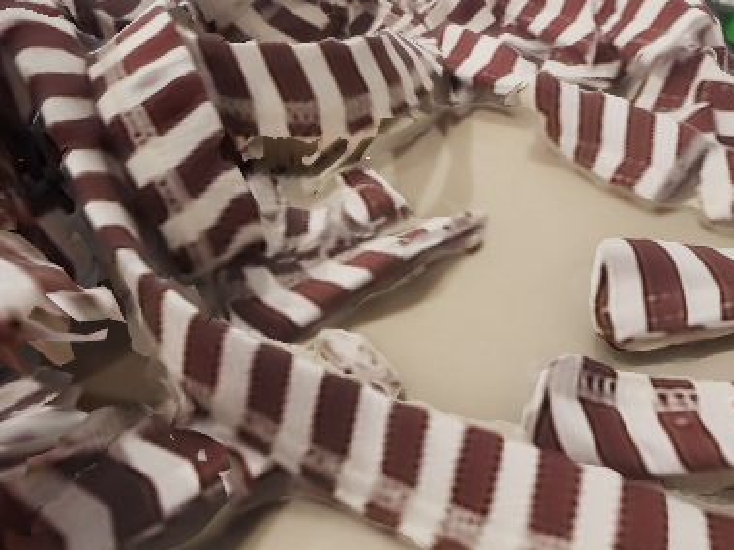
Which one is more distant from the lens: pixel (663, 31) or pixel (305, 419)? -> pixel (663, 31)
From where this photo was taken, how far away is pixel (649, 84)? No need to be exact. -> approx. 18 cm
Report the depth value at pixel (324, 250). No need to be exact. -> approx. 16 cm
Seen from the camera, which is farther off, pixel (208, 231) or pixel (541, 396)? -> pixel (208, 231)
